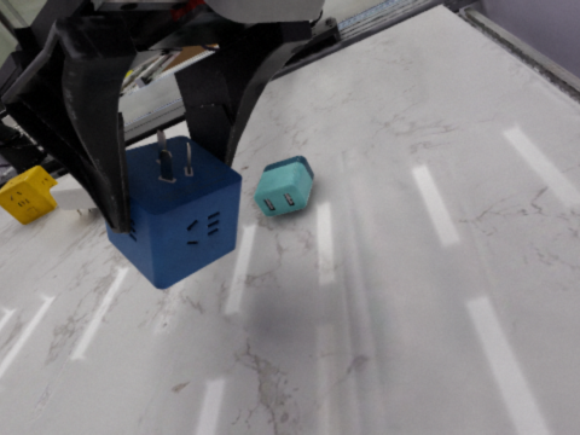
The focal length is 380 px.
Q: When you look at this photo, can you tell me which of the two, the yellow cube socket @ 32,196 or the blue cube socket @ 183,181, is positioned farther away from the camera that took it?
a. the blue cube socket
b. the yellow cube socket
A: b
Q: When you look at this photo, can you tell me which of the two, the teal usb charger plug @ 278,192 or the spot at pixel 463,33, is positioned farther away from the camera that took it?
a. the teal usb charger plug @ 278,192
b. the spot at pixel 463,33
A: b
Q: When you look at this photo, can you tell me which of the two, the spot at pixel 488,433 or the spot at pixel 346,257, is positioned farther away from the camera that took it?
a. the spot at pixel 346,257
b. the spot at pixel 488,433
A: a
Q: When you look at this photo, can you tell me which of the two, the spot at pixel 119,320 or the spot at pixel 10,98, is positioned farther away from the camera that took it?
a. the spot at pixel 119,320
b. the spot at pixel 10,98
A: a
Q: When you look at this photo, can you tell me which of the two, the spot at pixel 340,202 or the spot at pixel 419,267, is positioned farther away from the camera that took it?
a. the spot at pixel 419,267
b. the spot at pixel 340,202
A: b
Q: Measure the teal usb charger plug @ 278,192 to the spot at pixel 419,267, straight line.
a. 20 mm
b. 70 mm
c. 133 mm
d. 37 mm
A: c
